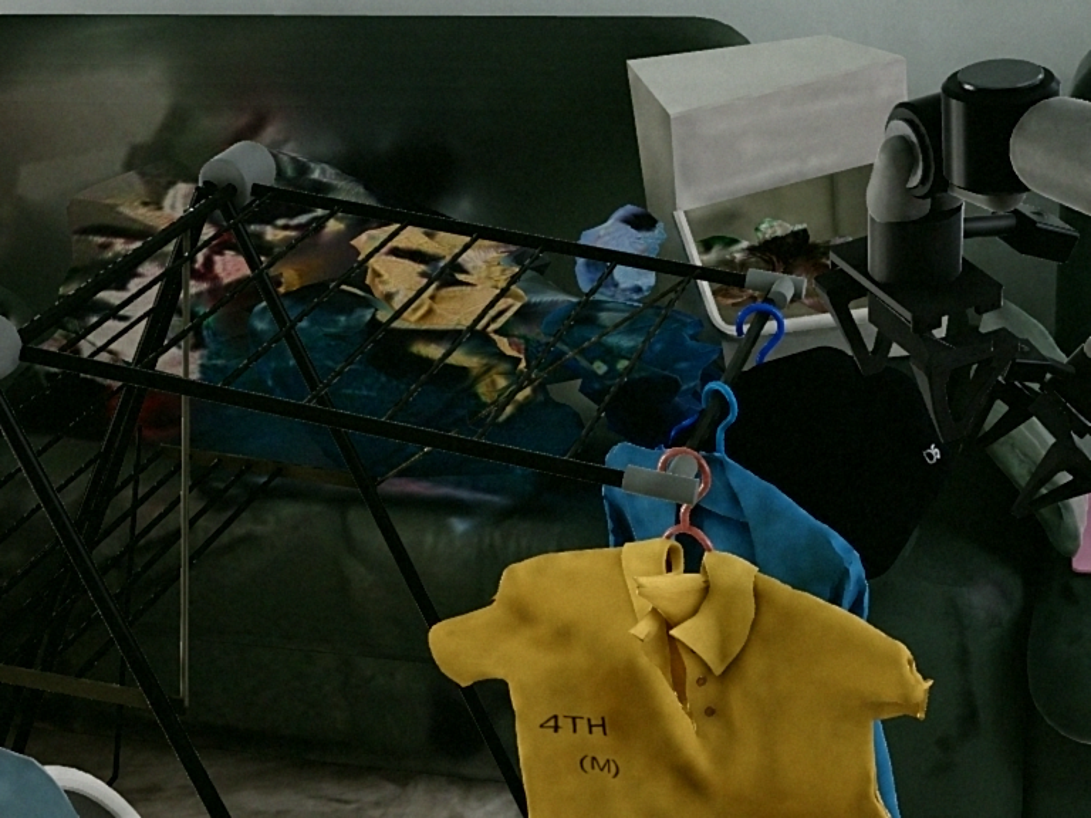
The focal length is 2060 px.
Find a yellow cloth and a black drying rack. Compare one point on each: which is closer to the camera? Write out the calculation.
Yellow cloth: pixel (686, 722), depth: about 201.4 cm
Black drying rack: pixel (243, 162), depth: about 250.9 cm
Comparison: 201.4 < 250.9
Closer: yellow cloth
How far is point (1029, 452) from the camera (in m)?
2.42
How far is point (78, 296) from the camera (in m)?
2.16
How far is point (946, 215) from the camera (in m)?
1.23
